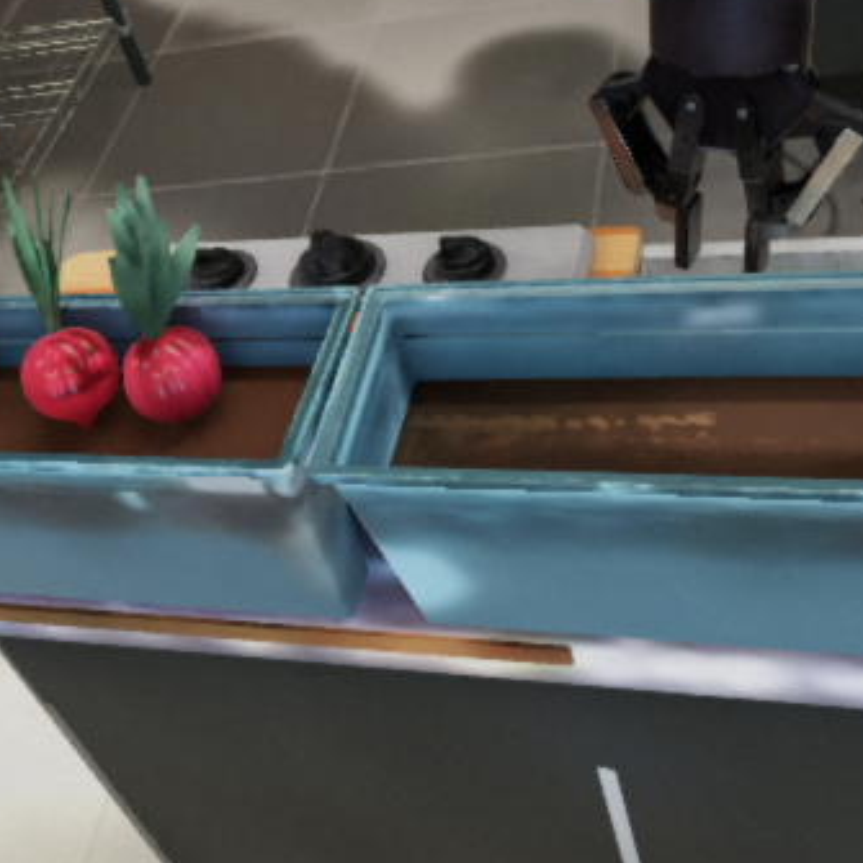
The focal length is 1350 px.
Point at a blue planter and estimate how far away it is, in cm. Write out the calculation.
Position in the image: (511, 426)
Endpoints: (716, 273), (726, 643)
Span in the image = sqrt((726 - 716)^2 + (643 - 273)^2) = 370 px
Physical span ≈ 14.1 cm
Depth = focal length * physical span / span in the image = 1350 * 14.1 / 370 = 51.4 cm
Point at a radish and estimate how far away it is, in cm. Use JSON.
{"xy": [60, 382], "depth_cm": 56.9}
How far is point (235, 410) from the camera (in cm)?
57.1
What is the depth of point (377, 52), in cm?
215.1
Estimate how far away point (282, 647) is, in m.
0.670
